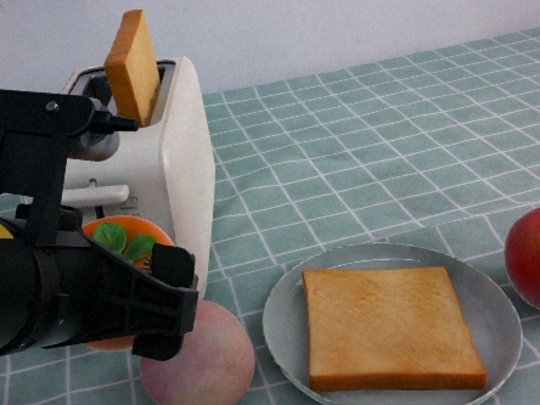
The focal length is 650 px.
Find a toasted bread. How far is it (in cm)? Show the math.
Position in the image: (365, 343)
Opposite edges: (308, 331), (467, 328)
Size in pixels = sqrt((467 - 308)**2 + (331 - 328)**2) = 159 px
True size ~ 11.1 cm
Depth = focal length * true size / size in pixels = 650 * 11.1 / 159 = 45.4 cm
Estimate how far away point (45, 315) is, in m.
0.271
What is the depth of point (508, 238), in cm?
48.7
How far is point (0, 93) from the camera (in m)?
0.308
